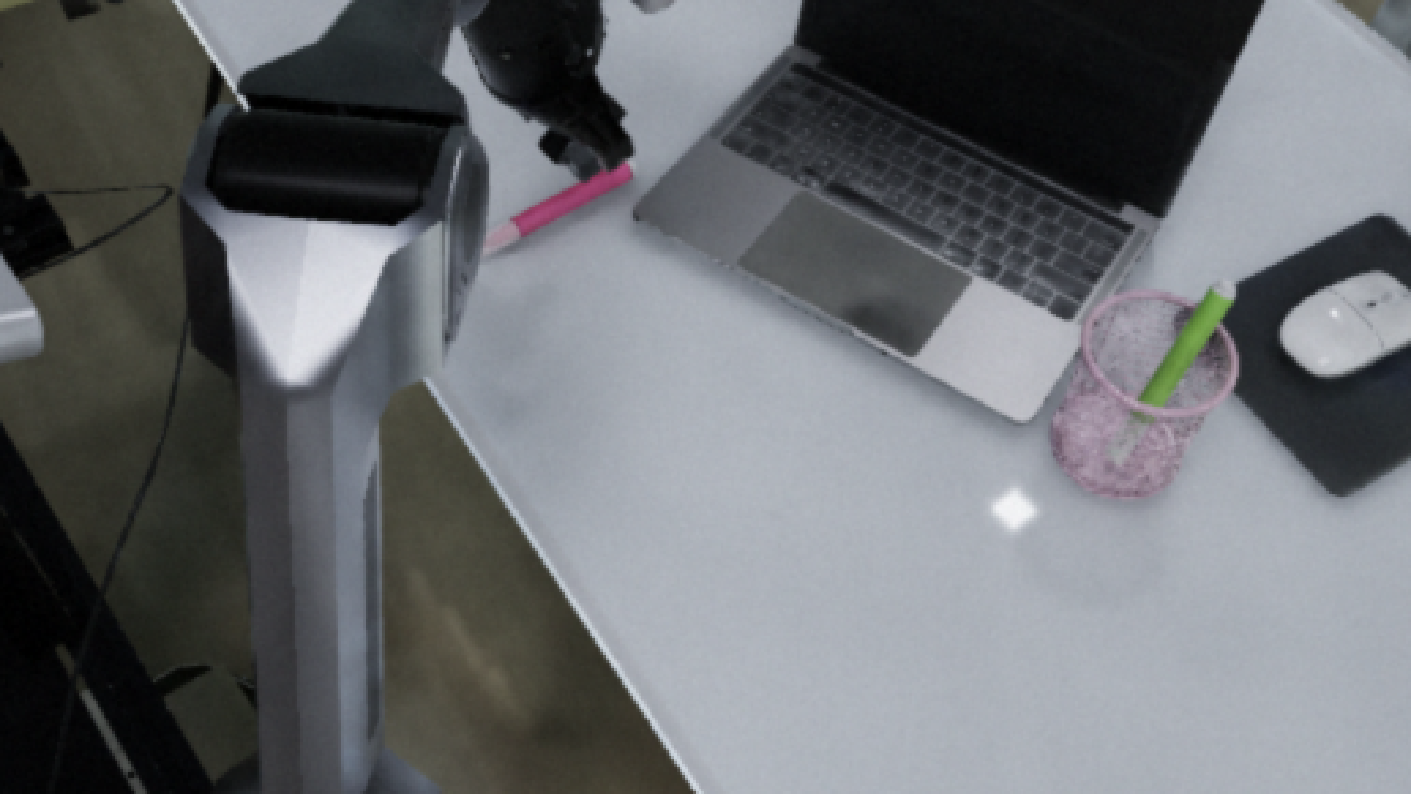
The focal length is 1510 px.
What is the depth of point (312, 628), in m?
0.538
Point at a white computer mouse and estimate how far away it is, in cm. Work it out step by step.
Position in the image: (1327, 350)
Endpoints: (1334, 284), (1373, 362)
Span in pixels = sqrt((1373 - 1334)**2 + (362 - 284)**2) = 87 px
Real span ~ 5.7 cm
Depth = focal length * real span / span in pixels = 1510 * 5.7 / 87 = 98.9 cm
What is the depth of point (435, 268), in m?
0.516
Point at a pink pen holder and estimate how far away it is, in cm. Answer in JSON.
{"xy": [1079, 443], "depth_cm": 91.3}
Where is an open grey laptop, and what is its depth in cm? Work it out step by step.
Position in the image: (970, 186)
Endpoints: (802, 4), (1173, 203)
Span in pixels = sqrt((1173 - 802)**2 + (203 - 4)**2) = 421 px
Real span ~ 29.3 cm
Depth = focal length * real span / span in pixels = 1510 * 29.3 / 421 = 105.1 cm
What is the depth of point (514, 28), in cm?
78.6
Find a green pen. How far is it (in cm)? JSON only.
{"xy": [1158, 397], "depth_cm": 86.9}
